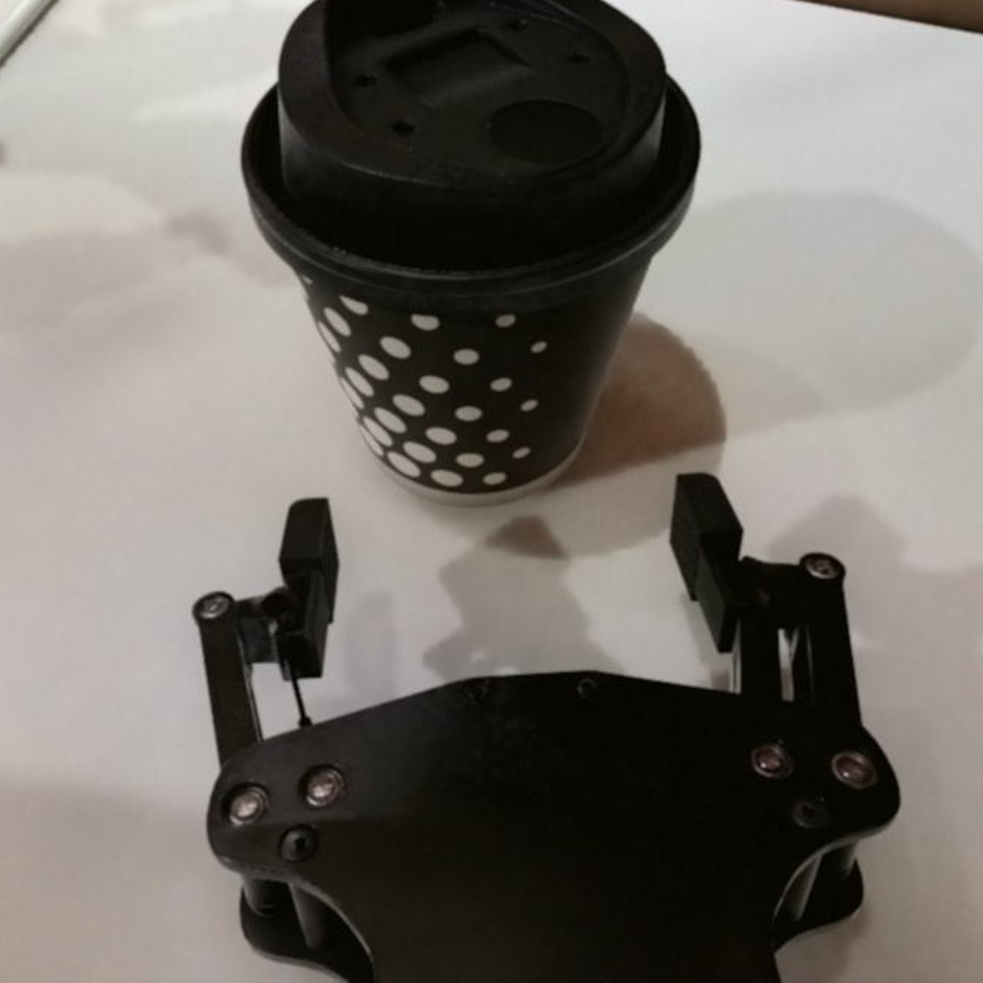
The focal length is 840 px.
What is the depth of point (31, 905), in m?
0.164
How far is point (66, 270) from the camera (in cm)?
28.1
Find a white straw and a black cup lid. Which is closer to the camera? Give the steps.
White straw: at (14, 25), depth ≈ 37.6 cm
Black cup lid: at (498, 31), depth ≈ 16.4 cm
Comparison: 16.4 < 37.6
Answer: black cup lid
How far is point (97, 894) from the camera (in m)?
0.165
